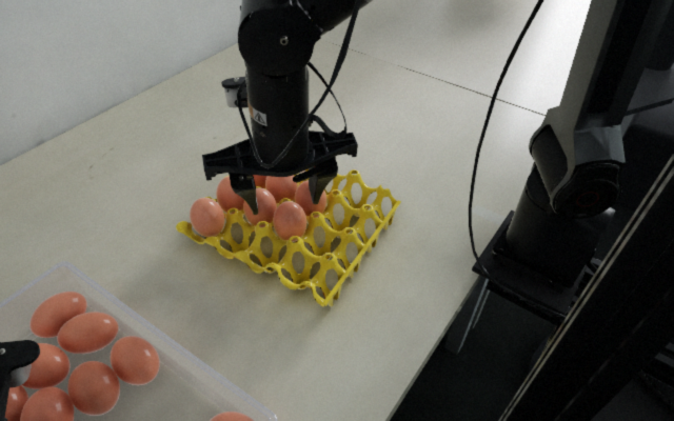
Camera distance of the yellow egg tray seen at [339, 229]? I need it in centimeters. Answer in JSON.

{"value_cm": 63.2}

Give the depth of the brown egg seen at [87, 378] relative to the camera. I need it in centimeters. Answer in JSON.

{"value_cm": 43.9}

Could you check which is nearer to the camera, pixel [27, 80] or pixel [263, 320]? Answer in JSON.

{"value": "pixel [263, 320]"}

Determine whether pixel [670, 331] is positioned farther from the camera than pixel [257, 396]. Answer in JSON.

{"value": false}

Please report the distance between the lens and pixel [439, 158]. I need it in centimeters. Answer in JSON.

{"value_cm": 74.9}

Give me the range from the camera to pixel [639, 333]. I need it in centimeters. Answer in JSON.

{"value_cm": 17.7}

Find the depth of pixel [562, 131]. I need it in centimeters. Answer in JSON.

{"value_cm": 44.0}

